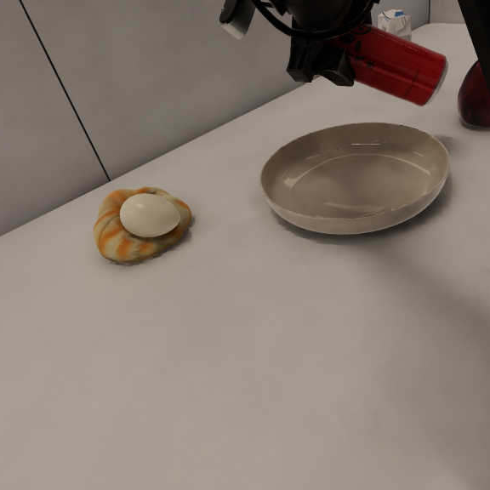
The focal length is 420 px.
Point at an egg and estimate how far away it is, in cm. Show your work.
Pixel: (139, 209)
Edges: (120, 215), (179, 215)
Size in pixels = 179 - 120 = 59 px
Actual size ≈ 6.0 cm
Depth = focal length * actual size / size in pixels = 420 * 6.0 / 59 = 42.7 cm
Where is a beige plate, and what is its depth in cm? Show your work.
Pixel: (314, 194)
Edges: (261, 190), (449, 166)
Size in pixels = sqrt((449 - 261)^2 + (190 - 166)^2) = 190 px
Actual size ≈ 21.0 cm
Depth = focal length * actual size / size in pixels = 420 * 21.0 / 190 = 46.4 cm
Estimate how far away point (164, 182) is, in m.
0.586
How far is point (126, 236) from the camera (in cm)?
44.6
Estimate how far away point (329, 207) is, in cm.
45.9
